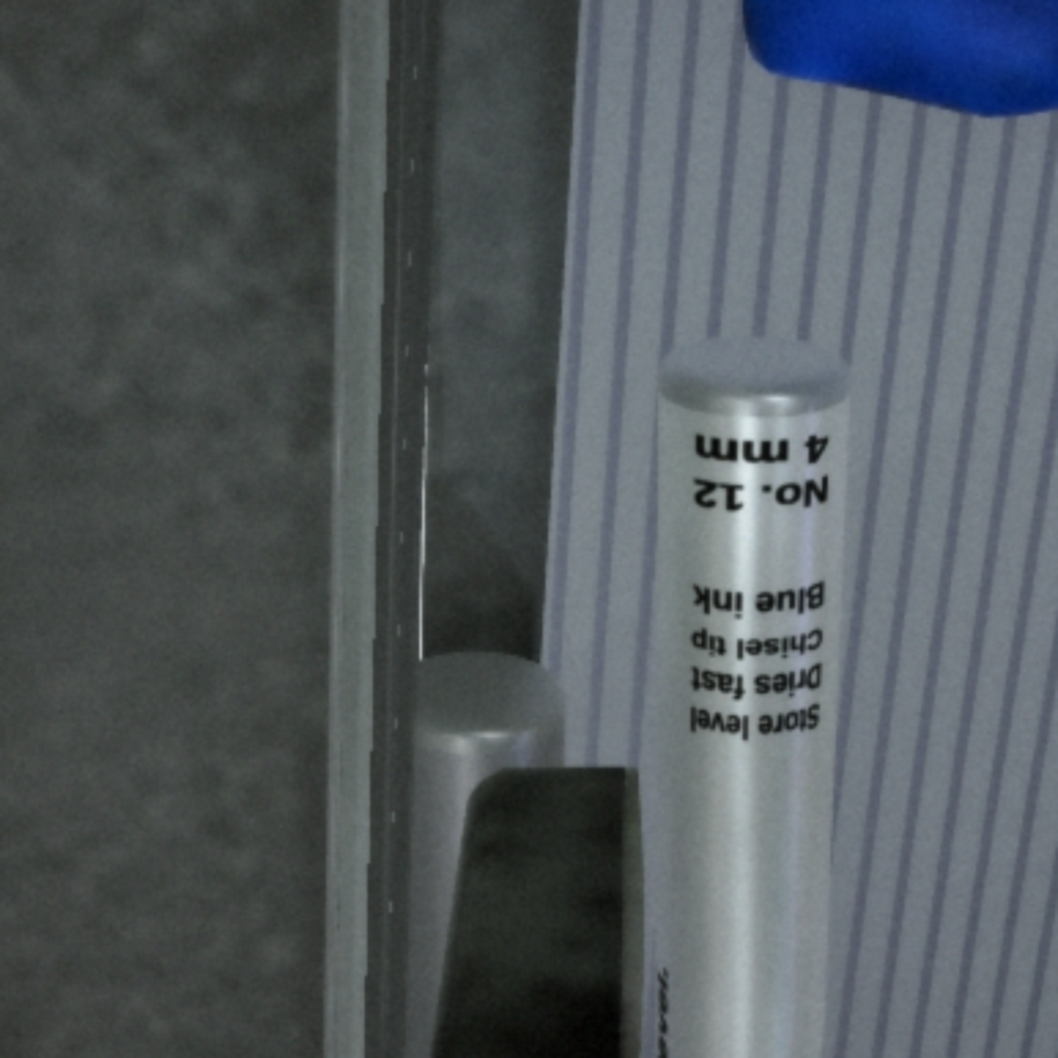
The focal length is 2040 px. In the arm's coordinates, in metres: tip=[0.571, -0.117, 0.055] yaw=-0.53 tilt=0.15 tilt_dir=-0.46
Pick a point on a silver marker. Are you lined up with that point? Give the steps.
Silver marker: at (746, 727)
Going straight down, the gripper lands at: (680, 517)
Gap right in the image: about 0.004 m
Gap up in the image: about -0.014 m
Image right, in the arm's axes = (cos(yaw), sin(yaw)) = (cos(-0.53), sin(-0.53)) = (0.863, -0.506)
Image up, in the arm's axes = (-sin(yaw), cos(yaw)) = (0.506, 0.863)
Move = gap right * image right + gap up * image up = 0.004 * (0.863, -0.506) + (-0.014) * (0.506, 0.863) = (-0.004, -0.014) m
Goal = tip + move = (0.571, -0.117) + (-0.004, -0.014) = (0.567, -0.131) m
Length of the move = sqrt((-0.004)^2 + (-0.014)^2) = 0.015 m
Lined up (within 0.02 m)? 0.015 < 0.02, so yes
